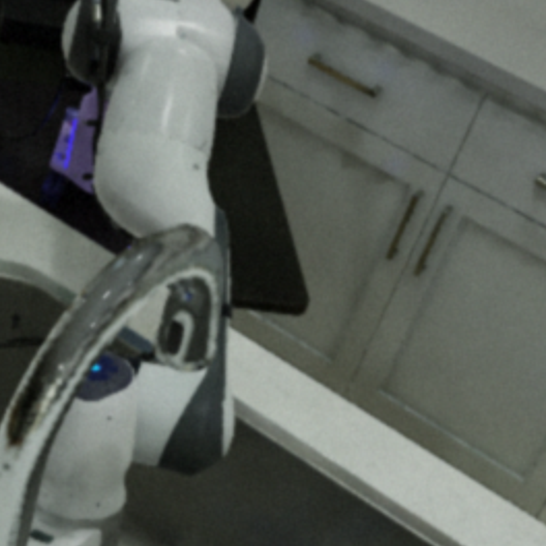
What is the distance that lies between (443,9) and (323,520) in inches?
52.57

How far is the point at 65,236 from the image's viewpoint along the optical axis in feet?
4.426

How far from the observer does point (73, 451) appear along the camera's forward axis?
3.275 ft

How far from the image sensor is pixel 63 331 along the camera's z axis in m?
0.651

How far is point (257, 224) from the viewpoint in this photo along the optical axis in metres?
1.825

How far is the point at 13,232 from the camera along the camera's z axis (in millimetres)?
1326

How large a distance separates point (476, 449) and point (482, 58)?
83.8cm

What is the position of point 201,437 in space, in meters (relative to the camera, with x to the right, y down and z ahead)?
(-0.066, 0.152, 1.080)

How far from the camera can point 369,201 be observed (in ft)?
7.886

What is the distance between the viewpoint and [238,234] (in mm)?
1788

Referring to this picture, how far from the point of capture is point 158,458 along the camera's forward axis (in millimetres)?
1096

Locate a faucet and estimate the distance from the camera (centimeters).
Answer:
(11, 487), 66.5 centimeters

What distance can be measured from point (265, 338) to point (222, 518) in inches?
54.63

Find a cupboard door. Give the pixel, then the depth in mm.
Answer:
[516,313], 2340 mm

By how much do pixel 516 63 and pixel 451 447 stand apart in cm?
83.1

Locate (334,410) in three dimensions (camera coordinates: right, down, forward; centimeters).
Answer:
(6.4, 14.6, 124.7)
